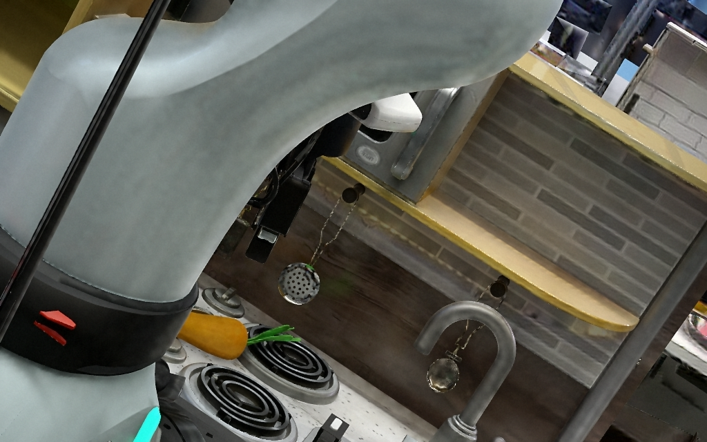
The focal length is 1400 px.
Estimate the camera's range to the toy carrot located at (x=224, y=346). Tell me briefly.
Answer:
Close to 4.8 feet.
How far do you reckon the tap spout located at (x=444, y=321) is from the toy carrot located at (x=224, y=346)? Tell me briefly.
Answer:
Best guess: 0.8 feet.
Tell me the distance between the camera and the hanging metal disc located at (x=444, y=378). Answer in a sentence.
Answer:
The camera is 5.1 feet from the hanging metal disc located at (x=444, y=378).
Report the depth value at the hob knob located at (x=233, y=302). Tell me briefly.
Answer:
Around 5.2 feet.
